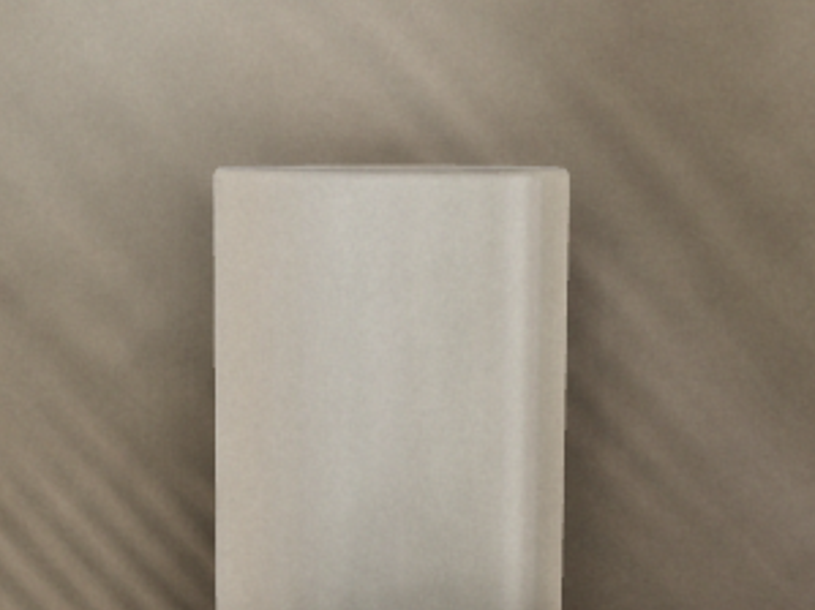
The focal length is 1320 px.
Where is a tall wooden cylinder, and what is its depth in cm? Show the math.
Pixel: (336, 494)
Opposite edges: (216, 487), (564, 487)
Size in the image = 564 - 216 = 348 px
Actual size: about 2.8 cm
Depth = focal length * actual size / size in the image = 1320 * 2.8 / 348 = 10.6 cm
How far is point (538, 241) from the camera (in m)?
0.100
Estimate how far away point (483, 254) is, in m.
0.096
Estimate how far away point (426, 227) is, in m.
0.095
